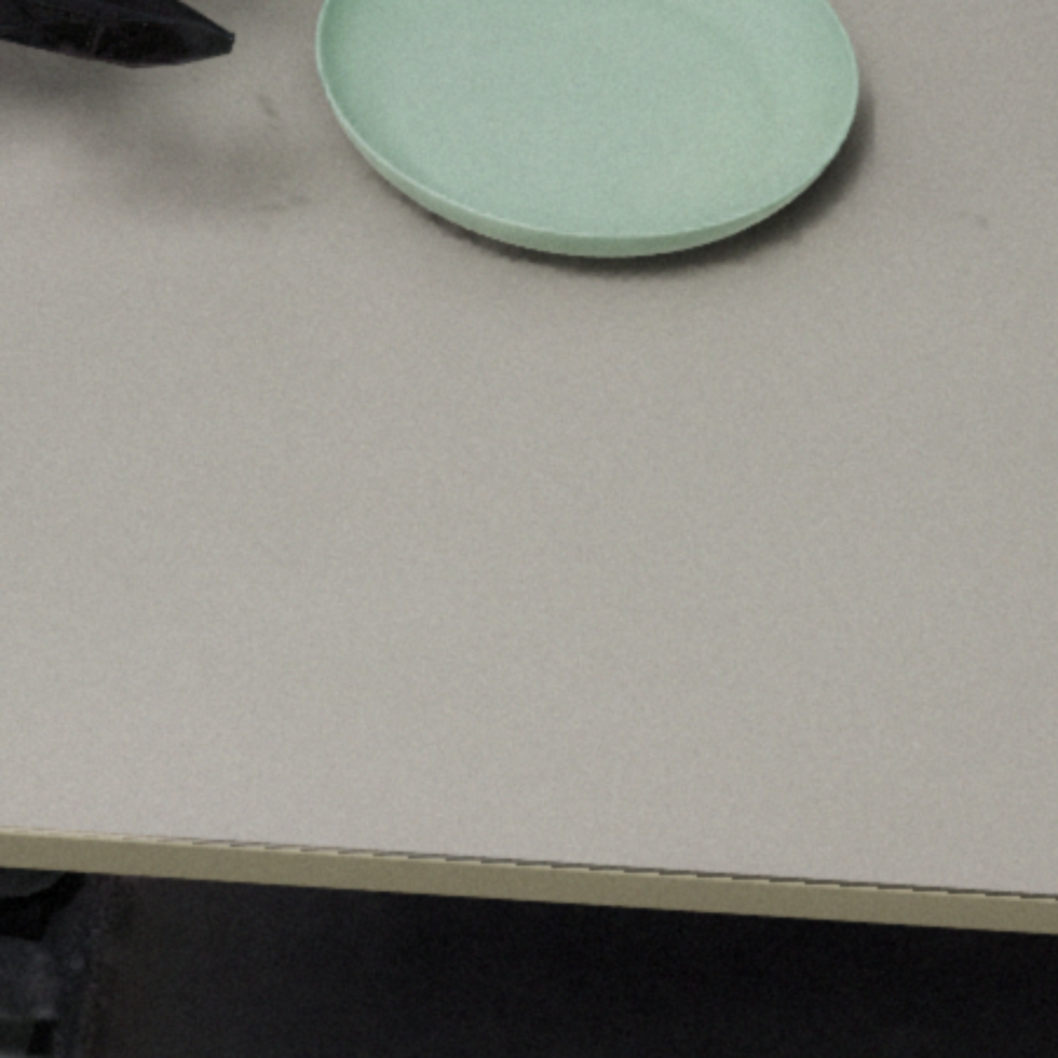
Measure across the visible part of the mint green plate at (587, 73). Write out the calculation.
Physical size ≈ 19.3 cm
Edge pixels: (316, 35), (856, 112)
Size in the image = sqrt((856 - 316)^2 + (112 - 35)^2) = 545 px
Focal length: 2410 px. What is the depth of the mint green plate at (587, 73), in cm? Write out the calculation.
Distance from the camera = focal length * physical size / size in the image = 2410 * 19.3 / 545 = 85.3 cm
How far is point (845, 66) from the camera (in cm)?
86.7
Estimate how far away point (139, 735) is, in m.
0.662
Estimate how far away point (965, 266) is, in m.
0.837
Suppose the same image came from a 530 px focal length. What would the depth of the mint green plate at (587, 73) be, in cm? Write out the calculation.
Distance from the camera = focal length * physical size / size in the image = 530 * 19.3 / 545 = 18.8 cm
